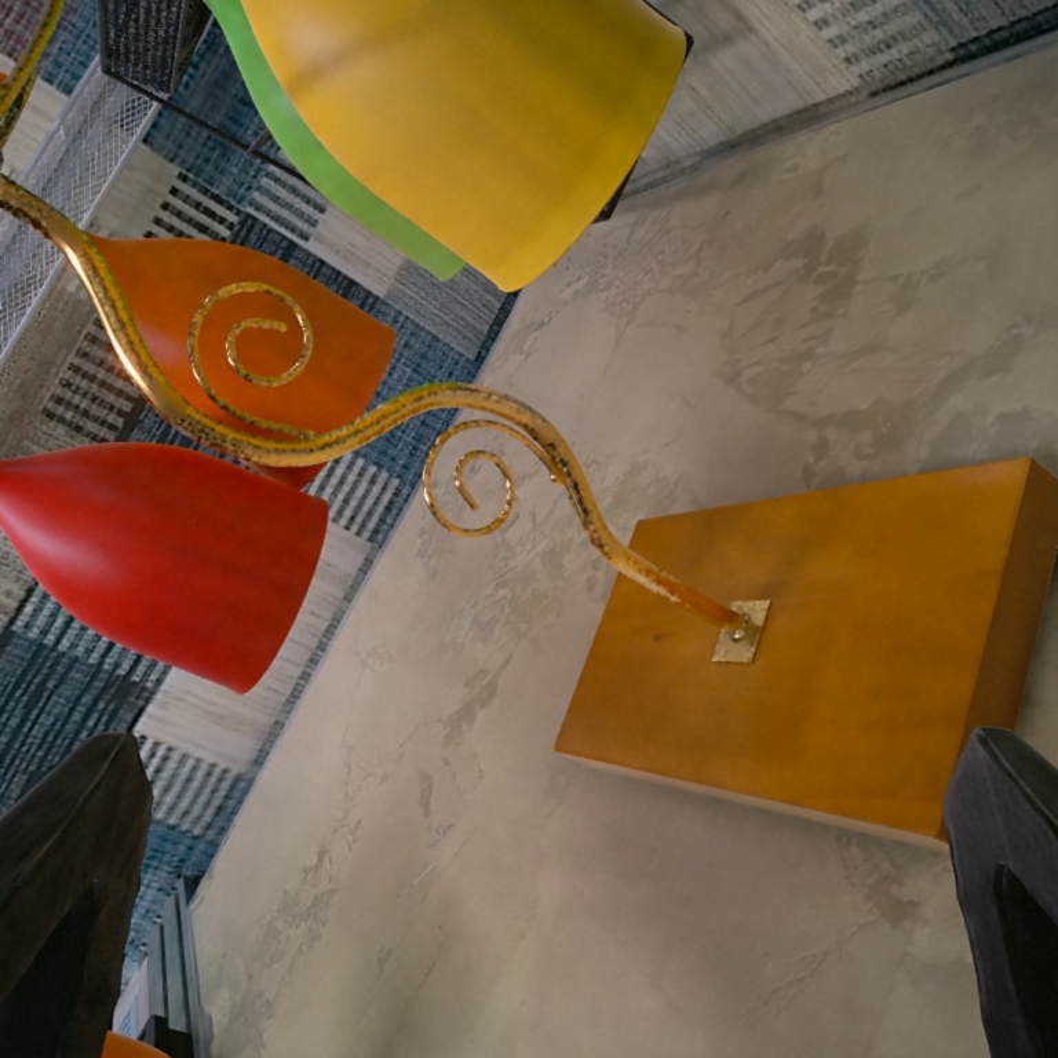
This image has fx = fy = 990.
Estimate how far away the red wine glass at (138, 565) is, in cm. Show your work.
True size ≈ 7.4 cm
Edge pixels: (110, 640), (184, 447)
Apparent size = √((184 - 110)² + (640 - 447)²) = 207 px
Distance = focal length × true size / apparent size = 990 × 7.4 / 207 = 35.4 cm
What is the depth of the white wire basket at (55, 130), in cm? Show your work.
True size ≈ 6.7 cm
Edge pixels: (56, 119), (127, 163)
Apparent size = √((127 - 56)² + (163 - 119)²) = 84 px
Distance = focal length × true size / apparent size = 990 × 6.7 / 84 = 79.0 cm
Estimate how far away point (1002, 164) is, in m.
0.416
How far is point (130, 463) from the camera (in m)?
0.349
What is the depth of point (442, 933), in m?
0.501
